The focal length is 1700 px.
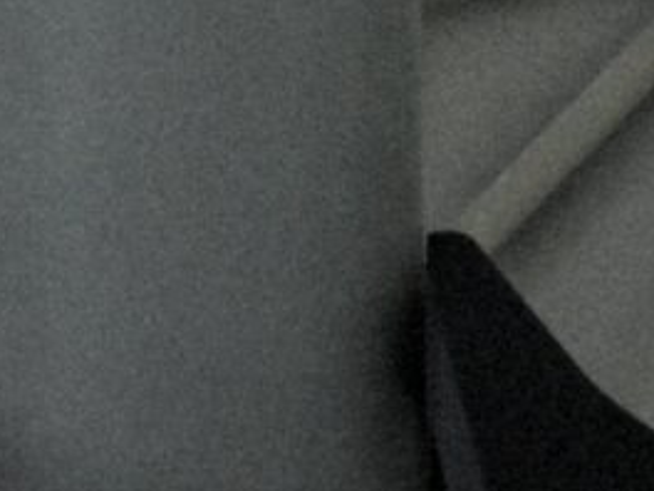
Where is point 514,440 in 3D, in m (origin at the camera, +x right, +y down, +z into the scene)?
(0.009, 0.009, 0.082)

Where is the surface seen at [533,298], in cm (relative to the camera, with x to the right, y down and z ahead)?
(4.4, 1.1, 36.3)

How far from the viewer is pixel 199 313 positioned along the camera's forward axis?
0.331 ft

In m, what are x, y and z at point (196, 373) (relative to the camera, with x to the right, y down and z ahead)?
(-0.008, 0.008, 0.101)

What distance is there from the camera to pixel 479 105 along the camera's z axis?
378 mm

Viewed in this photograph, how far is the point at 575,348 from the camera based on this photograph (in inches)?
14.11

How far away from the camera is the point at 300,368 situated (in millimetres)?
104

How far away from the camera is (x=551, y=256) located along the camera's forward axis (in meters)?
0.365

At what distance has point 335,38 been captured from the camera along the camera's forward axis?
0.102 metres

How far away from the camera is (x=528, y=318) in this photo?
100 millimetres

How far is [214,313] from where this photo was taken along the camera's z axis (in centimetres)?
10.1

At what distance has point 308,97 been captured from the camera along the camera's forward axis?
0.334 ft
